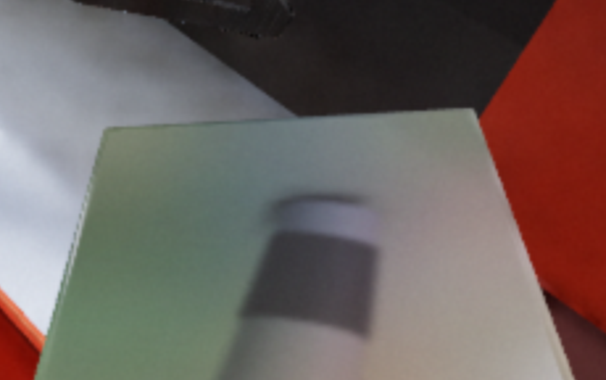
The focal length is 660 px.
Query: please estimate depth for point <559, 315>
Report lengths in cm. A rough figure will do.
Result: 35 cm
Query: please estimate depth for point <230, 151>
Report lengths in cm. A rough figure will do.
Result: 12 cm
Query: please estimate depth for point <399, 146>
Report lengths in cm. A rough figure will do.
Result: 12 cm
